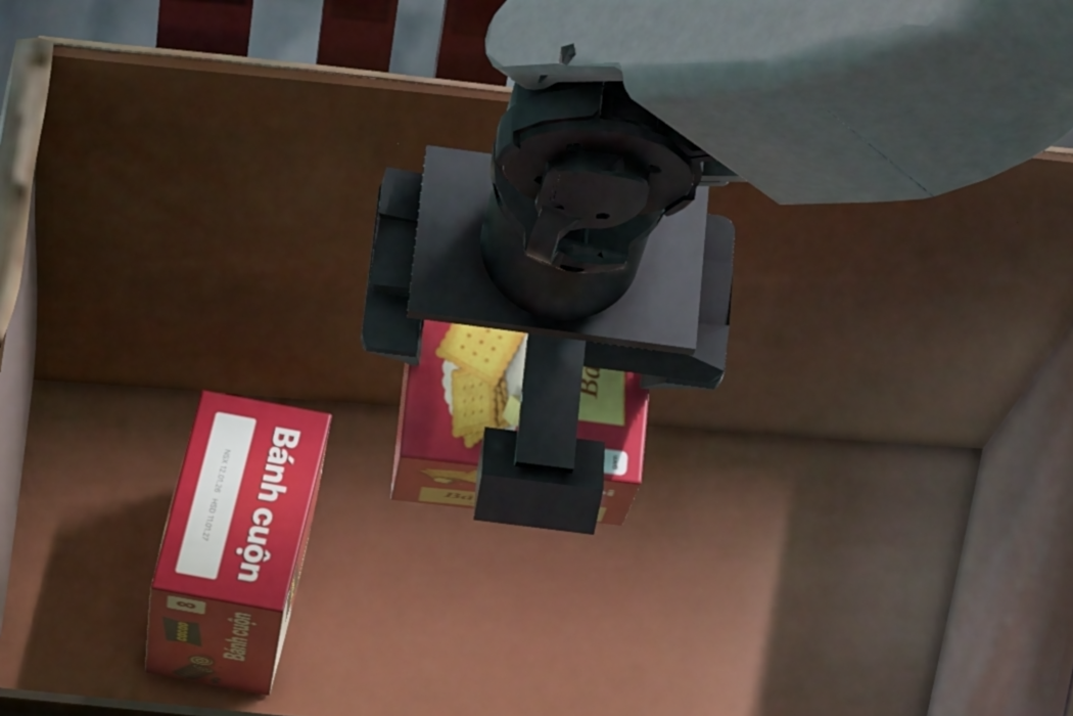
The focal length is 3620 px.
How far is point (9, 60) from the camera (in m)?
2.36
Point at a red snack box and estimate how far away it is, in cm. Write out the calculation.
Pixel: (205, 638)
Edges: (164, 527), (304, 557)
Size in pixels = √((304 − 164)² + (557 − 527)²) = 143 px
Actual size ≈ 6.3 cm
Depth = focal length × actual size ÷ size in pixels = 3620 × 6.3 ÷ 143 = 159.5 cm
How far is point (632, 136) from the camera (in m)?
1.13
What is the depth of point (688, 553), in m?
1.75
